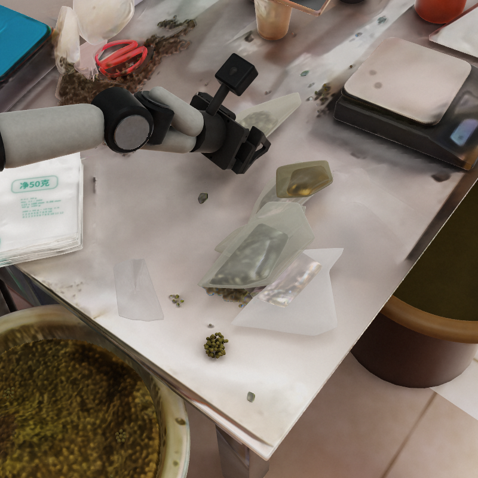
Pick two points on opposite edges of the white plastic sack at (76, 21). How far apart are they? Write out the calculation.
True size ~ 9.1 cm
Edge pixels: (59, 11), (107, 40)
Size in pixels = sqrt((107 - 59)**2 + (40 - 11)**2) = 56 px
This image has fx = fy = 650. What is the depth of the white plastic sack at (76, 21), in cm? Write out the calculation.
Distance = focal length * true size / size in pixels = 650 * 9.1 / 56 = 105.6 cm
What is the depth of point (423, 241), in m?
0.87
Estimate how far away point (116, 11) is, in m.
1.09
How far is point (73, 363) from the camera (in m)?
0.92
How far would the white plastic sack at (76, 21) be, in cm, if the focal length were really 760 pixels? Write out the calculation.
Distance = focal length * true size / size in pixels = 760 * 9.1 / 56 = 123.5 cm
